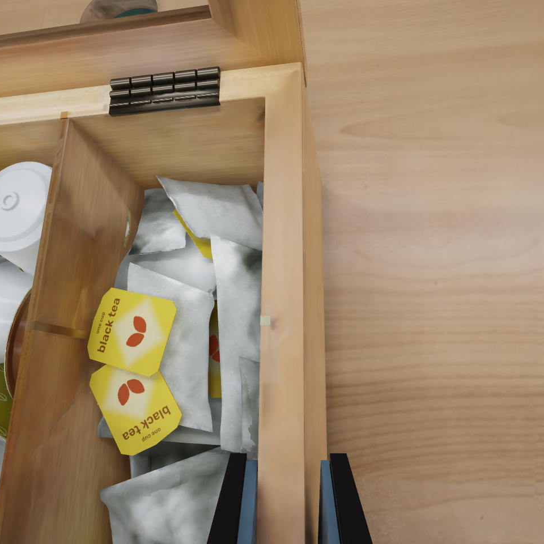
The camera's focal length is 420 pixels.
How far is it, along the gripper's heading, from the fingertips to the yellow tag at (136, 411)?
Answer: 30 millimetres
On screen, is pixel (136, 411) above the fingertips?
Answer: yes
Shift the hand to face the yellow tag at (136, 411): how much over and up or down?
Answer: 49 millimetres to the left, then 5 millimetres up
